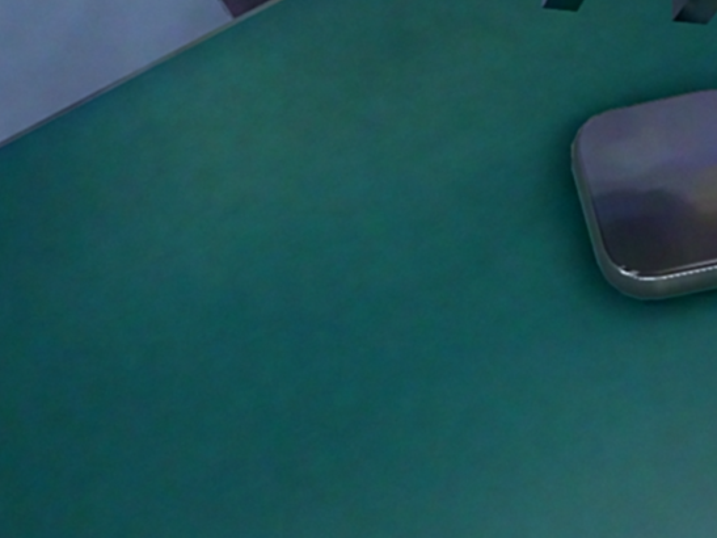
Along the camera's viewing axis, the spot at <188, 213> is 33.5 centimeters out.
The photo places the spot at <307, 108> at a depth of 34.5 centimeters.
The spot at <707, 37> is at a depth of 33.8 centimeters.
